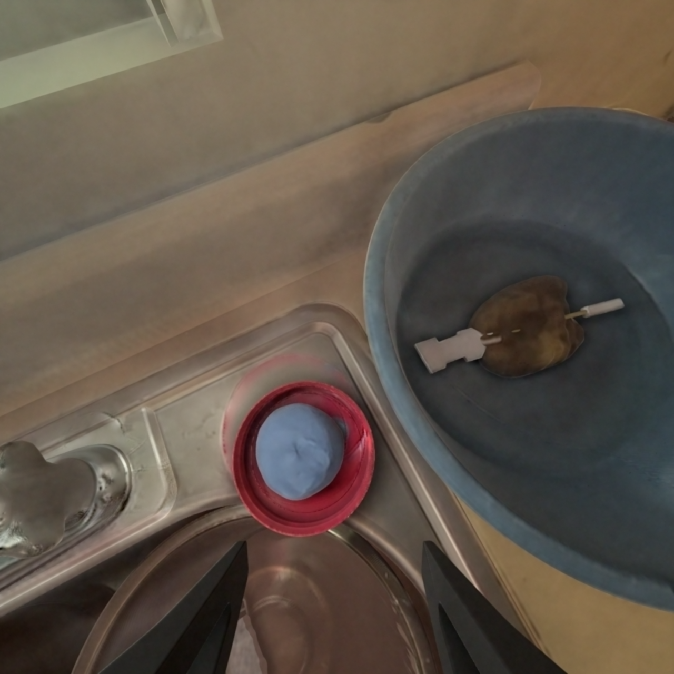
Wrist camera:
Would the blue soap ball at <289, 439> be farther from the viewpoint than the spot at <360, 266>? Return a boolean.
false
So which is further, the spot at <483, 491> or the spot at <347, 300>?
the spot at <347, 300>
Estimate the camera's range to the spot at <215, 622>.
6.7 cm
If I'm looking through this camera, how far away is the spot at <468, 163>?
15.8 cm
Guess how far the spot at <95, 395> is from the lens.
18.9 cm
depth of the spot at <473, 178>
16.9 cm
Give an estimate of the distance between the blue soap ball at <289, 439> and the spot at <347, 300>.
11.0 cm
